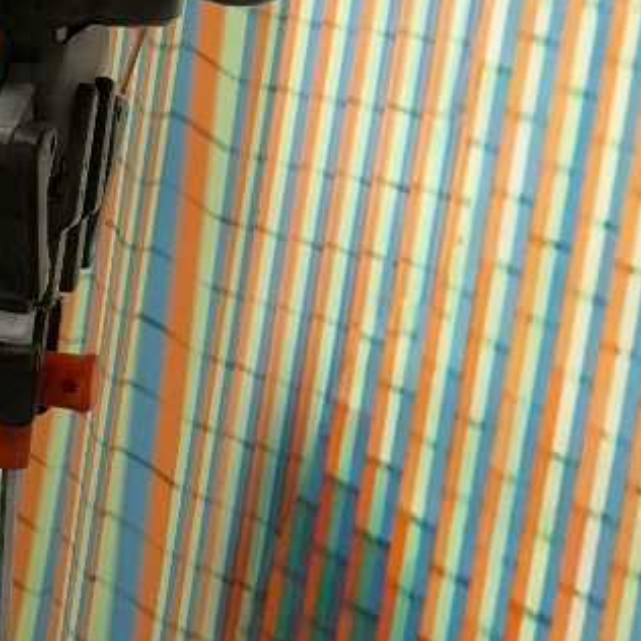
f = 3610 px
Weighing the surface at 59,429 against the surface at 380,82 for camera distance, the nearer is the surface at 380,82.
From the camera, the surface at 57,564 is more distant than the surface at 481,47 by 45 cm.
The surface at 337,579 is at a depth of 229 cm.
The surface at 94,617 sits 254 cm from the camera.
The surface at 100,278 and the surface at 481,47 are 49 cm apart.
From the look of it, the surface at 100,278 is 258 cm from the camera.
The distance separating the surface at 380,82 and the surface at 57,564 is roughly 54 cm.
